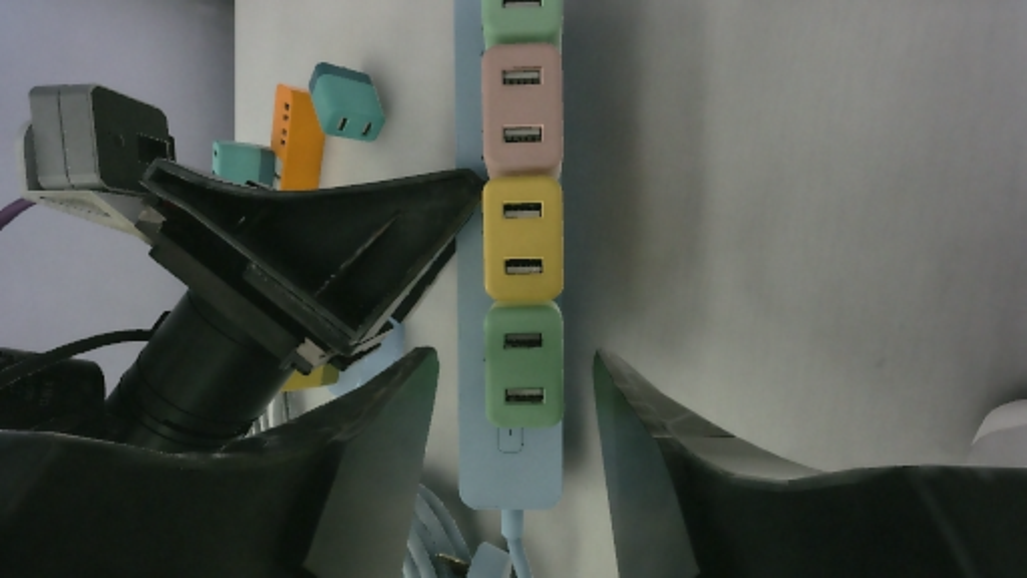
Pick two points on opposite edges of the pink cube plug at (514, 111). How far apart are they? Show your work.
Actual size ~ 2.5 cm
Opposite edges: (483, 113), (561, 110)
Apparent size = sqrt((561 - 483)**2 + (113 - 110)**2) = 78 px
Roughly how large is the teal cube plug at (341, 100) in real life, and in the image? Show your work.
Actual size ~ 4.8 cm
Opposite edges: (310, 96), (380, 107)
Apparent size = sqrt((380 - 310)**2 + (107 - 96)**2) = 71 px
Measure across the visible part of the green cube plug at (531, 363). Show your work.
Actual size ~ 2.5 cm
Opposite edges: (485, 363), (563, 363)
Apparent size = 563 - 485 = 78 px
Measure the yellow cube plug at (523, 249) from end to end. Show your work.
Actual size ~ 4.0 cm
Opposite edges: (523, 177), (523, 301)
Apparent size = 301 - 177 = 124 px
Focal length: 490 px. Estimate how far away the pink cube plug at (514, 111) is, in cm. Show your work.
Depth = focal length * actual size / apparent size = 490 * 2.5 / 78 = 15.7 cm
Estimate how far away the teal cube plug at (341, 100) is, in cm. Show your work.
Depth = focal length * actual size / apparent size = 490 * 4.8 / 71 = 33.1 cm
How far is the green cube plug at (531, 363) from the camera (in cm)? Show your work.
Depth = focal length * actual size / apparent size = 490 * 2.5 / 78 = 15.7 cm
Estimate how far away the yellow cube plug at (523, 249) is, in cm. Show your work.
Depth = focal length * actual size / apparent size = 490 * 4.0 / 124 = 15.8 cm
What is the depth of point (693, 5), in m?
0.18
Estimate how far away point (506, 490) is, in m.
0.21
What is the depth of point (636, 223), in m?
0.20
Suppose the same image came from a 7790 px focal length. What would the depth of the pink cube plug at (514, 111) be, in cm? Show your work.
Depth = focal length * actual size / apparent size = 7790 * 2.5 / 78 = 249.7 cm
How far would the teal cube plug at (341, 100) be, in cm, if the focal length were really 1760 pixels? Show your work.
Depth = focal length * actual size / apparent size = 1760 * 4.8 / 71 = 119.0 cm
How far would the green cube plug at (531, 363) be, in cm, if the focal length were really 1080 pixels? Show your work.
Depth = focal length * actual size / apparent size = 1080 * 2.5 / 78 = 34.6 cm
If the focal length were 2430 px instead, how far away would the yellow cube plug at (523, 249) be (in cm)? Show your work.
Depth = focal length * actual size / apparent size = 2430 * 4.0 / 124 = 78.4 cm
